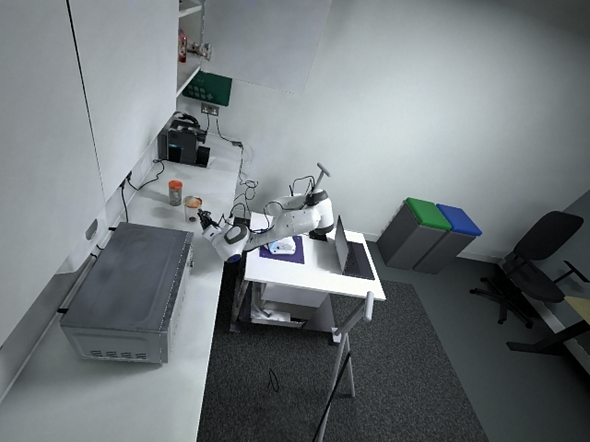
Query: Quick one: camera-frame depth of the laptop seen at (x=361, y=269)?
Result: 1.84 meters
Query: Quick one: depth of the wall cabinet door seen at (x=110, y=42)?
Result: 0.45 meters
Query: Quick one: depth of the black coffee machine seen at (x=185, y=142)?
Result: 1.73 meters
